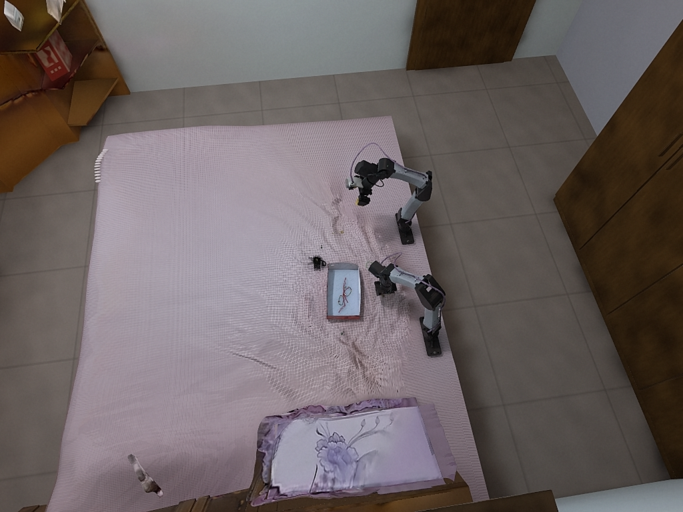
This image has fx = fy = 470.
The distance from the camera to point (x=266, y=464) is 6.2 feet.
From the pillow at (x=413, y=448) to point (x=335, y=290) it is 2.8 feet.
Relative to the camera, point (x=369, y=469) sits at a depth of 5.9 feet.
